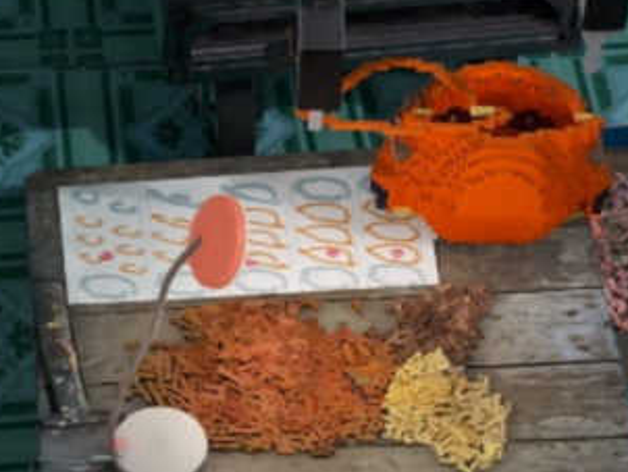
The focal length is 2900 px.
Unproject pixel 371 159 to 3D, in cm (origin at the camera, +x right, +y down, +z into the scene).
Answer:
(6.4, -8.7, 326.7)

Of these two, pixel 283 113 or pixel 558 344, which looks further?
pixel 283 113

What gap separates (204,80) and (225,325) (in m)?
0.440

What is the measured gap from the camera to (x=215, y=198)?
2795mm

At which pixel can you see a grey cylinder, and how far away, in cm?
(71,402), 301.3 cm

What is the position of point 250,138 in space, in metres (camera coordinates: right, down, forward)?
(-0.077, -0.119, 3.547)

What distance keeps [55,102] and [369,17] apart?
468mm

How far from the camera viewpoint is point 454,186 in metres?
3.087

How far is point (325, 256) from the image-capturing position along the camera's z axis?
3.169 metres

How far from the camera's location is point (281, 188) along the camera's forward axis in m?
3.229

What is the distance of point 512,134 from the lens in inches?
127.31

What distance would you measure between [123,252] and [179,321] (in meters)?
0.116

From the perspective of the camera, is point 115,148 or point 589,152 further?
point 115,148

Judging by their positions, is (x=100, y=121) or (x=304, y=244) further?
(x=100, y=121)

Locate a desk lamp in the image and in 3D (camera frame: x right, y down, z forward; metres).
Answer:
[177, 458], at (-0.139, 0.227, 2.962)

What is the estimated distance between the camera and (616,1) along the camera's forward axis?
9.332 ft

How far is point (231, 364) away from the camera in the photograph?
3.037 metres

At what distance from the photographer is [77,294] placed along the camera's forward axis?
311.6 cm

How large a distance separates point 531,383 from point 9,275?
2.515 ft
